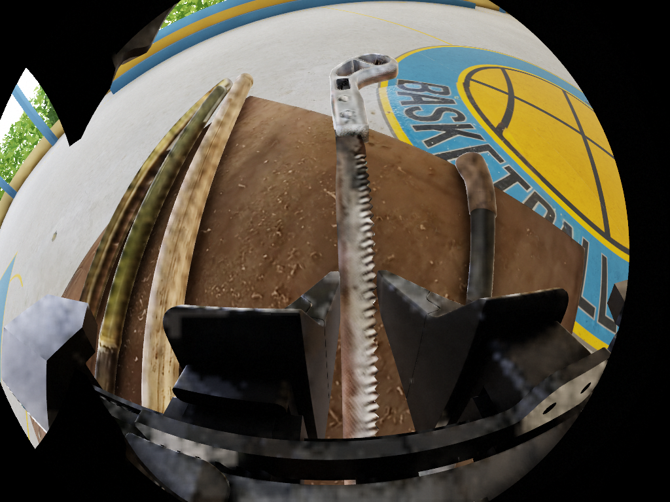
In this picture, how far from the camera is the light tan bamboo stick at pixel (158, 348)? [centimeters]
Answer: Estimated at 14.9 centimeters.
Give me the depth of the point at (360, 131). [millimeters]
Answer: Somewhere near 150 millimeters.
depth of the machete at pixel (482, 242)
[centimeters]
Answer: 18.0 centimeters from the camera.
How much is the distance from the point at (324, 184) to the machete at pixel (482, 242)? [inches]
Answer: Straight line: 6.2 inches.
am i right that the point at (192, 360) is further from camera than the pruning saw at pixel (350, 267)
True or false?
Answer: False.
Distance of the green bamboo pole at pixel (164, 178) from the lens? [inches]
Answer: About 9.9 inches from the camera.
